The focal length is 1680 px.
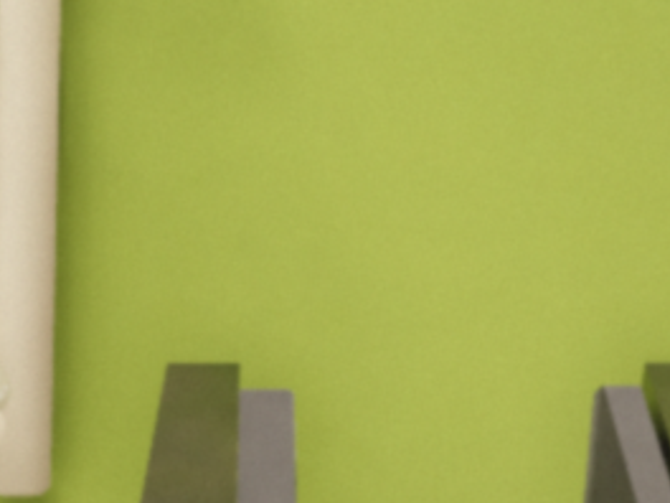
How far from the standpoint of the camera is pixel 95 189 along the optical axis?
0.425 ft

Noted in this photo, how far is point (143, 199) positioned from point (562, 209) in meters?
0.033

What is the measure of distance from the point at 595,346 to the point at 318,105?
29 millimetres

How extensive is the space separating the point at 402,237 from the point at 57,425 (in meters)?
0.031

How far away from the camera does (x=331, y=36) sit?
0.430ft

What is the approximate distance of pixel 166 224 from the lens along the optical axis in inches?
5.11

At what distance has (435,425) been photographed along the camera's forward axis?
0.131 meters

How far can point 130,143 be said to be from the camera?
0.426ft

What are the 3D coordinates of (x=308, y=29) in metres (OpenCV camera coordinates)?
(-0.002, -0.017, 0.131)

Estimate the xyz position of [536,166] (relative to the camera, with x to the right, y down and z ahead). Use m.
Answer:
(0.016, -0.007, 0.132)

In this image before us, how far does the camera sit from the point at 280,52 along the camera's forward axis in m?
0.131

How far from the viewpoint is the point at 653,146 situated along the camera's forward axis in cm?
13.3

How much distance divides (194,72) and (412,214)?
0.067 ft

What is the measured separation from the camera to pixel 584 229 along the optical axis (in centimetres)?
13.3

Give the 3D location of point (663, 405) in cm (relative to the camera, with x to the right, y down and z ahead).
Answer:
(1.8, 0.8, 9.1)

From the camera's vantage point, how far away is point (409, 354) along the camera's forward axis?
13.1cm

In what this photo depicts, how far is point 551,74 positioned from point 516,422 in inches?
1.08

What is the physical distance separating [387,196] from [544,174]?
1.3 cm
